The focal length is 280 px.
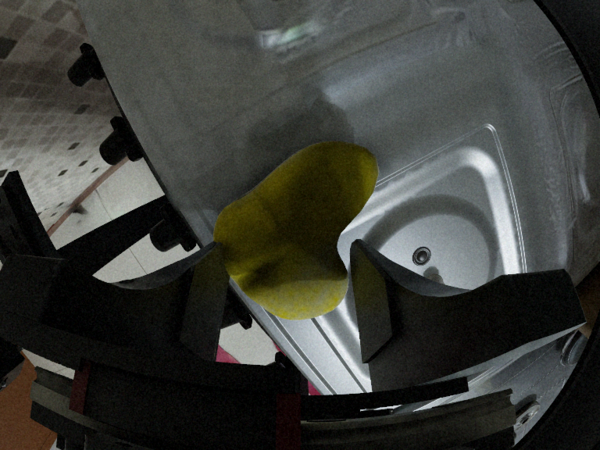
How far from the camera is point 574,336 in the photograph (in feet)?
0.697

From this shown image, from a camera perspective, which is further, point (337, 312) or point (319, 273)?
point (337, 312)

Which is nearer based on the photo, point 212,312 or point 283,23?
point 212,312

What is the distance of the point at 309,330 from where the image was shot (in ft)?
0.652

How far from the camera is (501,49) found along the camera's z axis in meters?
0.142

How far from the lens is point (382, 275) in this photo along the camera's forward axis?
0.095 m

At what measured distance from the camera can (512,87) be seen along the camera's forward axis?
15.1 centimetres

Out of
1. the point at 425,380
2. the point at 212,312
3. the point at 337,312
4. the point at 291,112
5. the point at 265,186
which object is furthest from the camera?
the point at 337,312

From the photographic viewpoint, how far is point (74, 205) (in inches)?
37.18

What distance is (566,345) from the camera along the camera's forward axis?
0.219m

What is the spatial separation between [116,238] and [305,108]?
0.283 metres

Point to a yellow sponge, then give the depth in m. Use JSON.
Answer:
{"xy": [295, 200], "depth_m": 0.132}

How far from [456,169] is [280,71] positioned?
134mm

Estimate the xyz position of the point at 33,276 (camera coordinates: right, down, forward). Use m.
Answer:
(-0.046, 0.009, 0.032)

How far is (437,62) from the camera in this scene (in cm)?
14.8

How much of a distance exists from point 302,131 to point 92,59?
0.646 feet

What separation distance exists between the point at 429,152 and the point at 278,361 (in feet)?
0.727

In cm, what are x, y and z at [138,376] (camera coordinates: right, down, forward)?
(-2.0, 1.9, 2.8)
